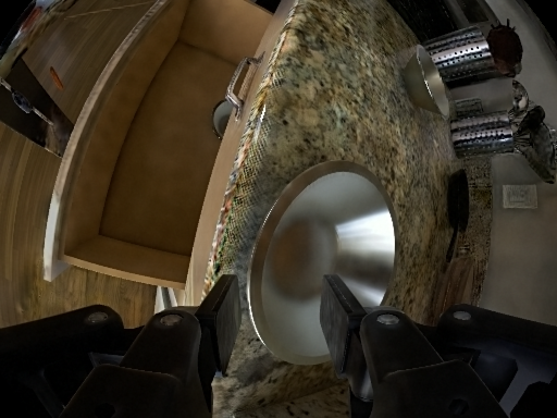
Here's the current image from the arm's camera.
Prompt: lateral delta fingertips to the silver metal bowl at (425, 82)
Options: 8 inches to the right | 8 inches to the left
Response: 8 inches to the right

Prompt: Using the camera on the wrist, should the hand be nudged up or down to point right at pixel (342, 16)?
Options: down | up
Response: up

Prompt: How much space is there between your fingertips and pixel (300, 58)?
Options: 2 inches | 8 inches | 4 inches | 5 inches
Response: 8 inches

